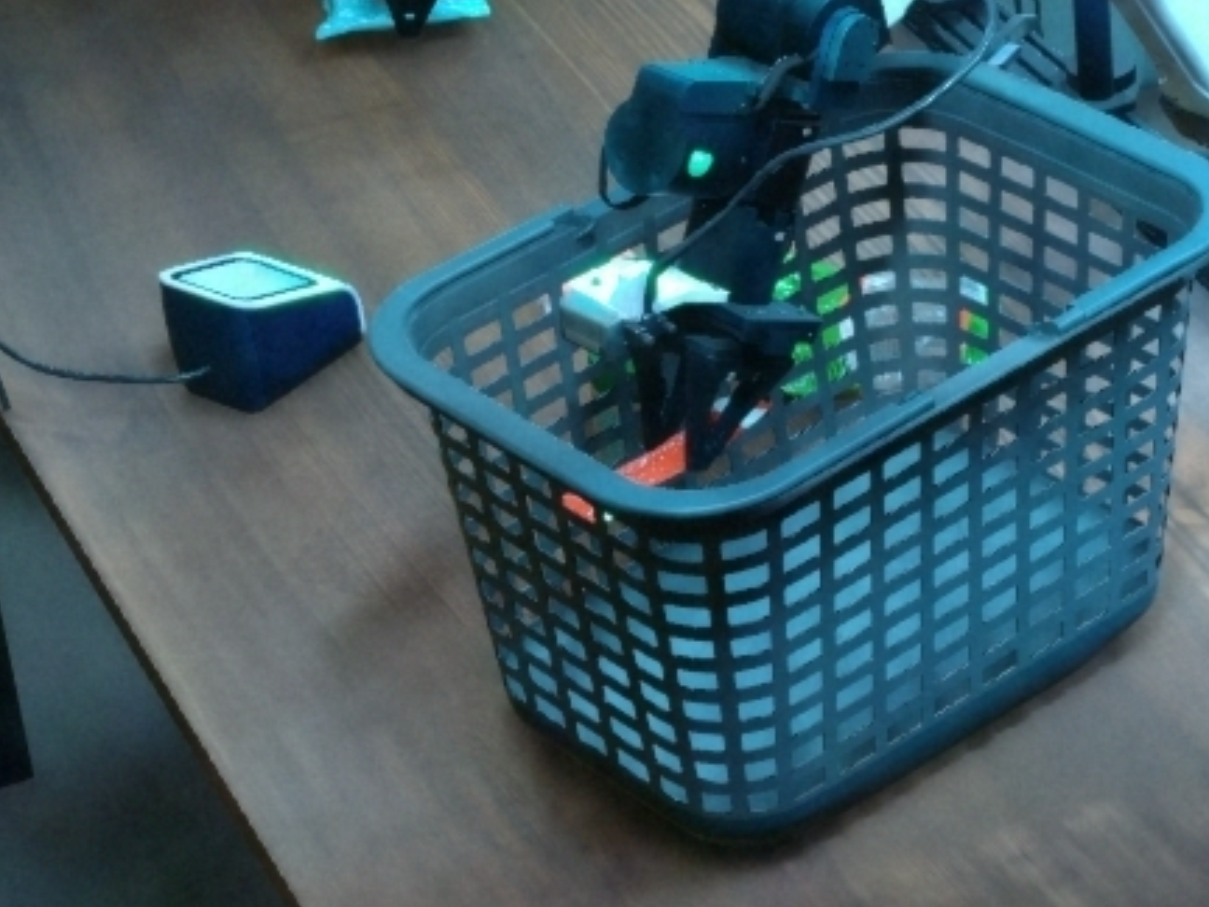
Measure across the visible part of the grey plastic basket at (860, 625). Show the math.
Physical size: about 41.7 cm
Edges: (481, 599), (1189, 316)
Apparent size = sqrt((1189 - 481)^2 + (599 - 316)^2) = 762 px
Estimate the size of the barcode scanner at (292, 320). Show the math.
Physical size: about 12.9 cm
Edges: (174, 350), (360, 304)
Apparent size = sqrt((360 - 174)^2 + (350 - 304)^2) = 192 px
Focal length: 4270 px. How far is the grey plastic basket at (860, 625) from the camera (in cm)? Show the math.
Depth = focal length * physical size / apparent size = 4270 * 41.7 / 762 = 233.7 cm
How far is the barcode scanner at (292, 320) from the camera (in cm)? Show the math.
Depth = focal length * physical size / apparent size = 4270 * 12.9 / 192 = 286.9 cm
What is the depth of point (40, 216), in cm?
307.1
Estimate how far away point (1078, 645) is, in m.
2.407
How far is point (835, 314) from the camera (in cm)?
255.7
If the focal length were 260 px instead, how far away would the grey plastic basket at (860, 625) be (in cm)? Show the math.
Depth = focal length * physical size / apparent size = 260 * 41.7 / 762 = 14.2 cm
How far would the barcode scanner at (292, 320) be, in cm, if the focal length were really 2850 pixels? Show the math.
Depth = focal length * physical size / apparent size = 2850 * 12.9 / 192 = 191.5 cm
